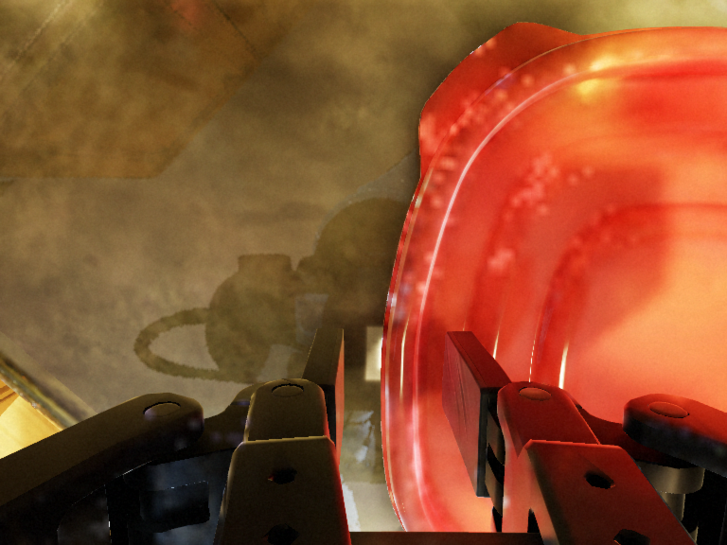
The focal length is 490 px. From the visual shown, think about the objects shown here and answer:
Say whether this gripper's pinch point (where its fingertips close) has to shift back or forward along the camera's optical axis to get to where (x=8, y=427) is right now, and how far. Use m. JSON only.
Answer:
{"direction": "forward", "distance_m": 1.002}

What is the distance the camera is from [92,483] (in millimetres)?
61

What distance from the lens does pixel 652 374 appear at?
0.410 ft

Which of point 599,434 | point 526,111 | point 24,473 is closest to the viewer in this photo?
point 24,473

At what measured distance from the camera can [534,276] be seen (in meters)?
0.124

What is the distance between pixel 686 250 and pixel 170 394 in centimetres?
11.9

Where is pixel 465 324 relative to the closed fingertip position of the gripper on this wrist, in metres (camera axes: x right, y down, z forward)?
(0.019, -0.011, 0.003)

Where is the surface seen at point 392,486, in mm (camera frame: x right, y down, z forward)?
(8, 57, 131)

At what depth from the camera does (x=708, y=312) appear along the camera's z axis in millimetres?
122

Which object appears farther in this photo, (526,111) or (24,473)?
(526,111)

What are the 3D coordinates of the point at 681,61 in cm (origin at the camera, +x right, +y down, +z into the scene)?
(7.2, -4.8, 11.2)

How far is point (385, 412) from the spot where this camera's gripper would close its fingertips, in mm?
13

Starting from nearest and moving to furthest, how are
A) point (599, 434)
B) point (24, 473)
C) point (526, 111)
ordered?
point (24, 473), point (599, 434), point (526, 111)

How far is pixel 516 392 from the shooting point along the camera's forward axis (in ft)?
0.266

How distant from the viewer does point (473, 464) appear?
9.4 cm

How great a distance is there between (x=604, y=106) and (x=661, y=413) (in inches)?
3.06

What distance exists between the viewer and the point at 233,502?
47 mm

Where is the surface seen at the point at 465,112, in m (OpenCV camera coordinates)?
(0.024, -0.038, 0.115)

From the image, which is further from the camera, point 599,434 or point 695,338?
point 695,338

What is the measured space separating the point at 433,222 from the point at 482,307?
0.093ft

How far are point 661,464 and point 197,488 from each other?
68 mm

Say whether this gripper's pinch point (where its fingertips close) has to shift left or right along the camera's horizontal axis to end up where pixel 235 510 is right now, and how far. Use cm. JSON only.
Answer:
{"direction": "left", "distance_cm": 2.0}

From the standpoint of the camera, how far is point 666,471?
0.071 metres

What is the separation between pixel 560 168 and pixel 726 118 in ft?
0.137

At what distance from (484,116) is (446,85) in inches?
0.51

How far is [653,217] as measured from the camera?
119mm

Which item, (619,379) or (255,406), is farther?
(619,379)
